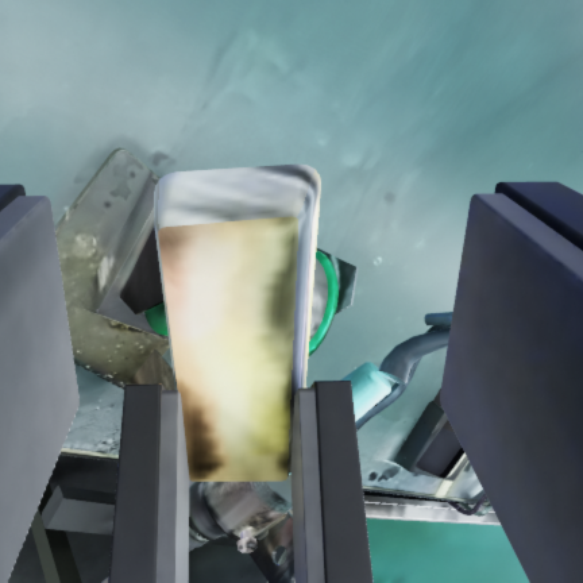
[request] Measured only along the gripper's pointing direction, how far away from the fingertips is the yellow sponge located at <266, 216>?
[reply] 1.1 in
[request] The soldering iron located at <412, 348> is how far from the camera?
[reply] 9.9 in
[request] Give the straight-line distance between pixel <142, 190> and the tool tip.
[reply] 11.8 in
